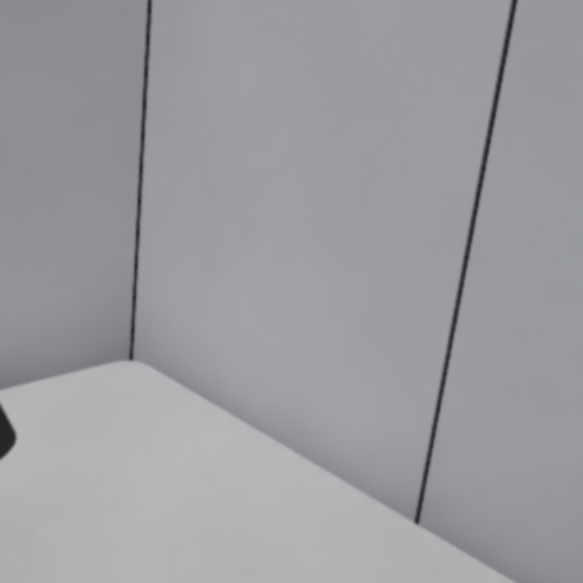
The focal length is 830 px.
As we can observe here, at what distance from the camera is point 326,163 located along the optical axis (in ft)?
2.333

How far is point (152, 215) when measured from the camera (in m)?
0.889

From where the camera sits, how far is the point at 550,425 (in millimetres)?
608

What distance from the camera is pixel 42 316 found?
855mm

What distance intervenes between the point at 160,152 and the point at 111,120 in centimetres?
5.8

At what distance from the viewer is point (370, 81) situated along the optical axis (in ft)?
2.189

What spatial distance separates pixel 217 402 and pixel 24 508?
10.46 inches

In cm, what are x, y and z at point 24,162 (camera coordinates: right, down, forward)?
(-25.7, -12.3, 79.0)

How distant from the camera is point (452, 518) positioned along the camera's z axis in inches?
26.83

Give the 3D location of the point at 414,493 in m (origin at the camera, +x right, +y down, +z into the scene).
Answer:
(0.102, 0.171, 0.705)

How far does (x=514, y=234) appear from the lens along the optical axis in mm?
603

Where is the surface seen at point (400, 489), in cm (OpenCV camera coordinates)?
(9.2, 17.0, 71.4)

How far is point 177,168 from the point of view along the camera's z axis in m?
0.848

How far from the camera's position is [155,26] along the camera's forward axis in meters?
0.837

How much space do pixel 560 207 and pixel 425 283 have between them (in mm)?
125
